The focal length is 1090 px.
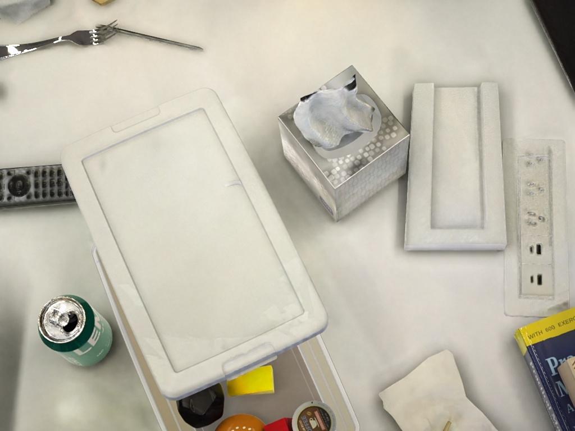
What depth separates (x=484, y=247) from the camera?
1325 millimetres

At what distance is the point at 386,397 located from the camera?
1267mm

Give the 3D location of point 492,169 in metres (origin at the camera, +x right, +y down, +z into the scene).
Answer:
(0.253, -0.057, 1.339)

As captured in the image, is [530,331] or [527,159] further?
[527,159]

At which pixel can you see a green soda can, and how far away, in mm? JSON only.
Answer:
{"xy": [92, 339], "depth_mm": 1238}

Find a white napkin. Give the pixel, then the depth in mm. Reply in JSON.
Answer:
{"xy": [439, 379], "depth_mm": 1266}

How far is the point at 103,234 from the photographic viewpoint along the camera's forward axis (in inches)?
48.76

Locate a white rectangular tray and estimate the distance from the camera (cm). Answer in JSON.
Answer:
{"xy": [457, 182], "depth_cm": 135.3}

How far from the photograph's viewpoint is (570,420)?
48.30 inches

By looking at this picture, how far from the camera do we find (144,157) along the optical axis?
1274 millimetres

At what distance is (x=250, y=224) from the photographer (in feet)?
4.072

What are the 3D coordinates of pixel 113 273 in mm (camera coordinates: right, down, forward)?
(-196, 65, 1222)

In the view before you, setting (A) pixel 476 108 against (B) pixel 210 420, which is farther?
(A) pixel 476 108

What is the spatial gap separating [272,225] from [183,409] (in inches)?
9.27

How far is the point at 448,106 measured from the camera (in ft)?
4.541

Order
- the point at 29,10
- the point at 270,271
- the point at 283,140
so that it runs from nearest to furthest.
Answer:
the point at 270,271 → the point at 283,140 → the point at 29,10

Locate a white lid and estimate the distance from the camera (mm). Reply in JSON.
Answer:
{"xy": [220, 281], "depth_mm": 1217}

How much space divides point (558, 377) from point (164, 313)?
0.454 m

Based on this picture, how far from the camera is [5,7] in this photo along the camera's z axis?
1450mm

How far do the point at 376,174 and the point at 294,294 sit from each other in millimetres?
189

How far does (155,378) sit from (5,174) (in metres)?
0.373
